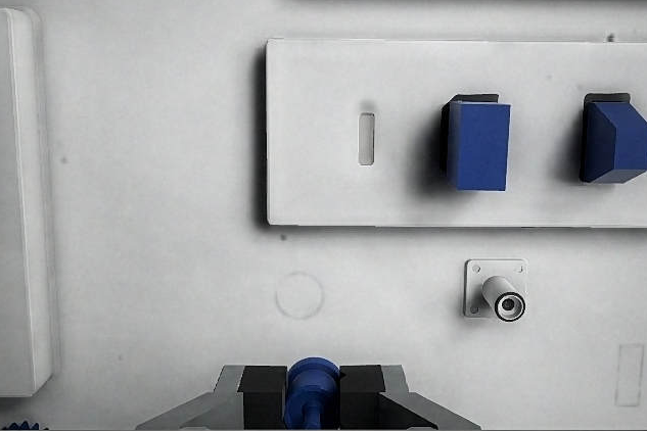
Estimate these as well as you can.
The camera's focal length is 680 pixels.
To land the fingertips on the blue block at <473, 137>, translate the gripper 3.9 cm right, 6.0 cm up and 1.4 cm forward.
To touch the small blue block at <625, 143>, the robot must shift its gripper 7.6 cm right, 5.8 cm up and 1.3 cm forward.
